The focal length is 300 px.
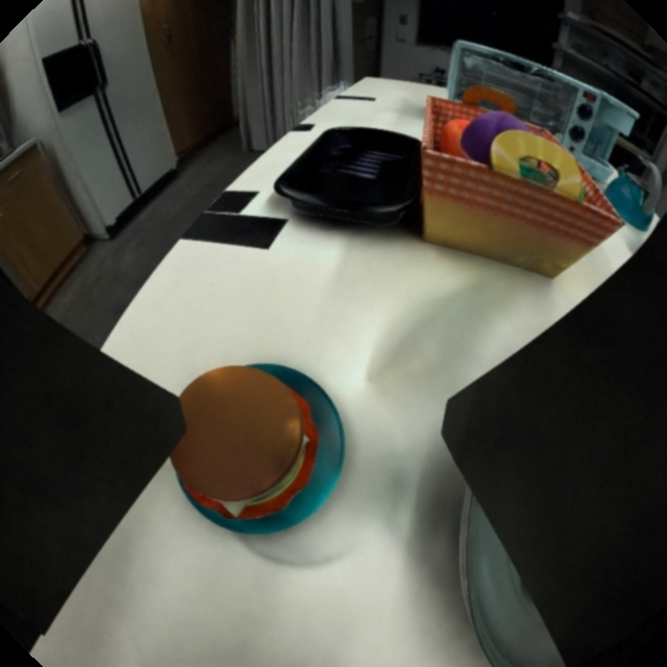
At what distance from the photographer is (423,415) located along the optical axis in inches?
6.95

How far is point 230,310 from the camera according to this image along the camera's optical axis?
224 millimetres

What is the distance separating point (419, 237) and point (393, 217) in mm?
31

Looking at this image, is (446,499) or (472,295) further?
(472,295)

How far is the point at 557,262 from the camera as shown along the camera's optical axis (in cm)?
22.6

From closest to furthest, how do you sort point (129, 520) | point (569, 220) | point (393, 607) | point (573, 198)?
point (393, 607) < point (129, 520) < point (573, 198) < point (569, 220)

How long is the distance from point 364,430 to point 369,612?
107 millimetres

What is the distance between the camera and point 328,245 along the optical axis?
0.266m

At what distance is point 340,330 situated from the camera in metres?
0.213

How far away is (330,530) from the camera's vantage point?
0.455 feet

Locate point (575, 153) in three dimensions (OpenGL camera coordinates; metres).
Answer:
(0.521, 0.387, -0.426)

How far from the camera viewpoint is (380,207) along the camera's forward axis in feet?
0.819

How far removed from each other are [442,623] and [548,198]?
286mm

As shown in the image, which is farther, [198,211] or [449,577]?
[198,211]

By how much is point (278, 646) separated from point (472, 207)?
12.69 inches

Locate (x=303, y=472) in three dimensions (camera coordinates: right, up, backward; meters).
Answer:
(-0.015, -0.069, -0.140)

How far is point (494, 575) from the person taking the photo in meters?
0.111

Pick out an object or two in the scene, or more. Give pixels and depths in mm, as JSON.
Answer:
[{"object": "black tray", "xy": [373, 189], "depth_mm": 324}, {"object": "teal kettle", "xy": [640, 208], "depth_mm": 319}, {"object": "toy burger", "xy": [245, 417], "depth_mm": 132}, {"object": "checkered basket", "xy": [459, 212], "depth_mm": 223}]
